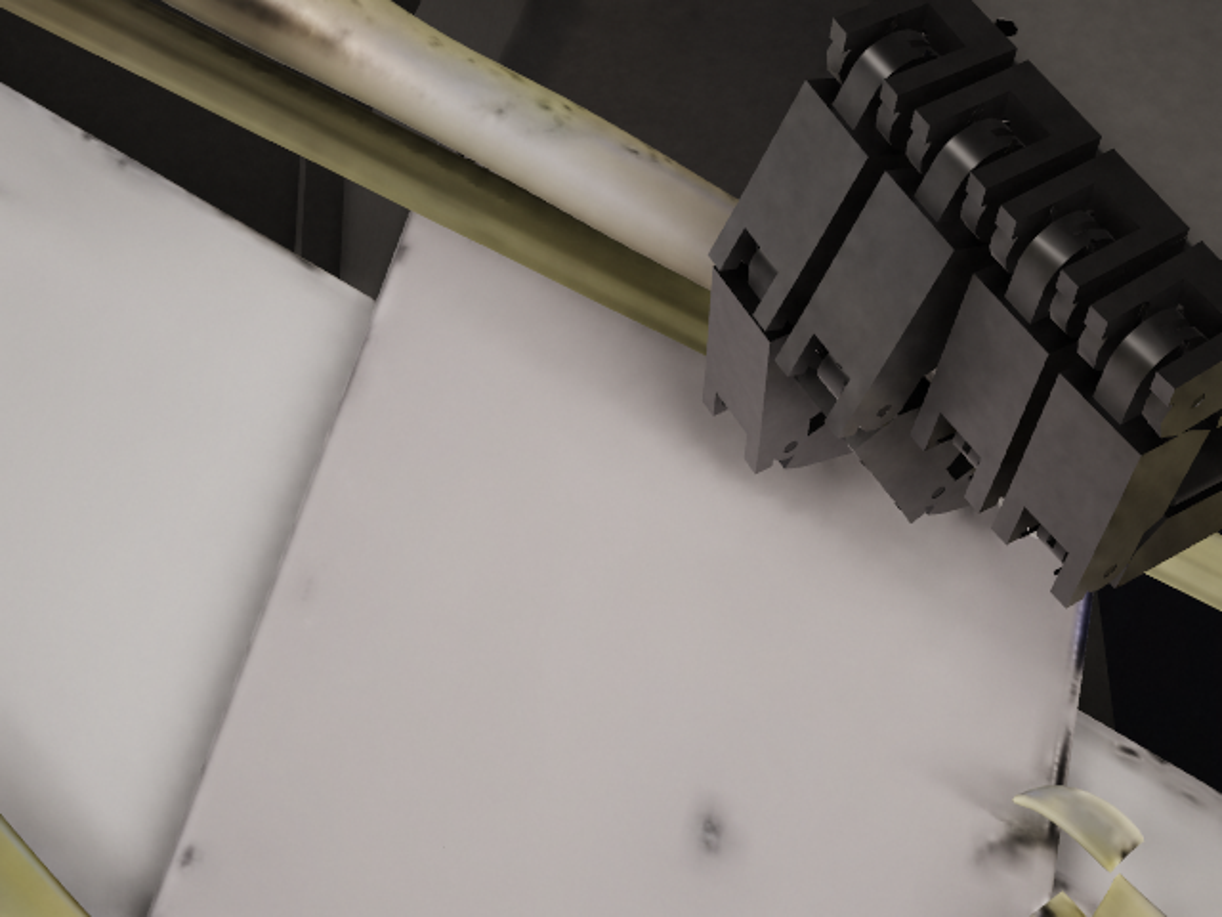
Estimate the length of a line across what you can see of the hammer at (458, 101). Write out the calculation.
Real span ≈ 2.5 cm
Edge pixels: (438, 141), (483, 55)
Apparent span = √((483 − 438)² + (141 − 55)²) = 97 px
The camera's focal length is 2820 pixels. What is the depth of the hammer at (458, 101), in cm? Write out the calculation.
Depth = focal length × real span ÷ apparent span = 2820 × 2.5 ÷ 97 = 72.7 cm
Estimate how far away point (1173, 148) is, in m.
0.585
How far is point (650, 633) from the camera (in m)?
0.681
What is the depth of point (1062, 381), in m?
0.570
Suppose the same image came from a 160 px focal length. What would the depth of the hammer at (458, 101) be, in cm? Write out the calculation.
Depth = focal length × real span ÷ apparent span = 160 × 2.5 ÷ 97 = 4.1 cm
